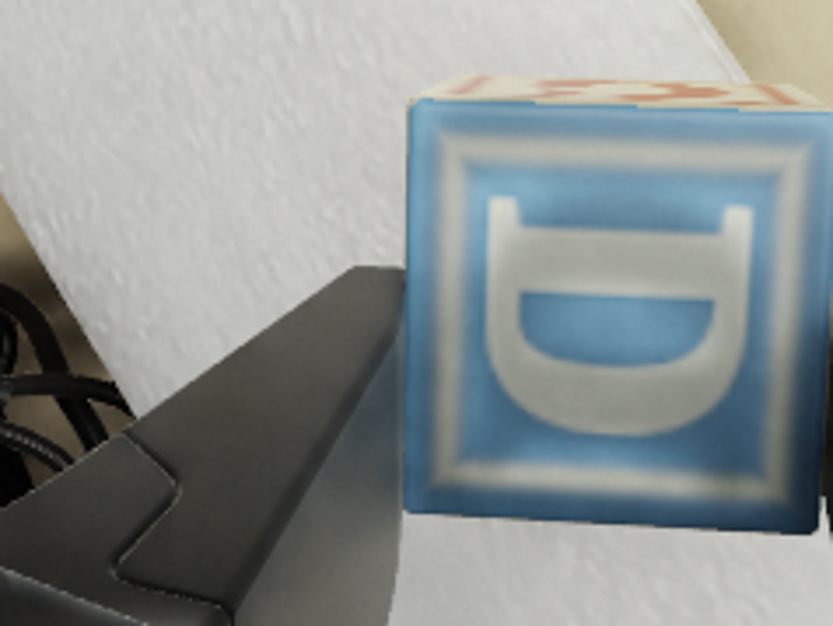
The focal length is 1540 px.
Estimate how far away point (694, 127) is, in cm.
10.1
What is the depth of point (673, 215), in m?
0.102
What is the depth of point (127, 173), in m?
0.254
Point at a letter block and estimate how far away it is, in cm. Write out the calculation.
Location: (565, 365)
Endpoints: (603, 523), (627, 81)
Apparent size = √((627 − 603)² + (523 − 81)²) = 443 px
Real size ≈ 3.1 cm
Distance from the camera = focal length × real size ÷ apparent size = 1540 × 3.1 ÷ 443 = 10.8 cm
